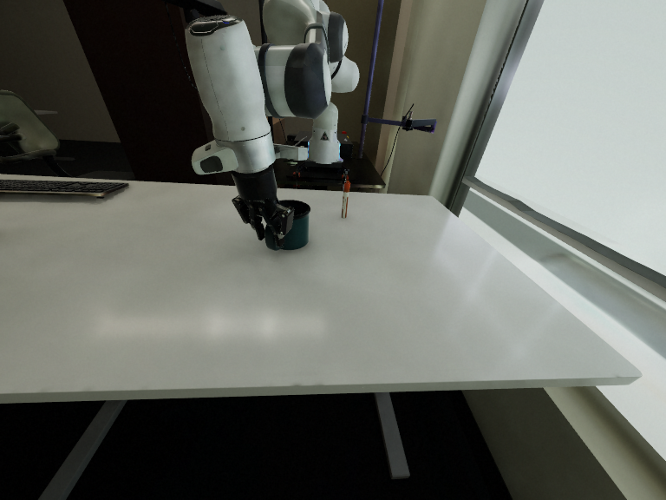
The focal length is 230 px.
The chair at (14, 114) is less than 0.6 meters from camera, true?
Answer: No.
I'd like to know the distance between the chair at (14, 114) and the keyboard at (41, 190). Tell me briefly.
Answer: Estimated: 0.983 meters.
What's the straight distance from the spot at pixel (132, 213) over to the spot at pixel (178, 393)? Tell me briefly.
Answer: Looks like 0.625 meters.
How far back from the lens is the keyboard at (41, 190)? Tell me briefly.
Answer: Maybe 0.719 meters.
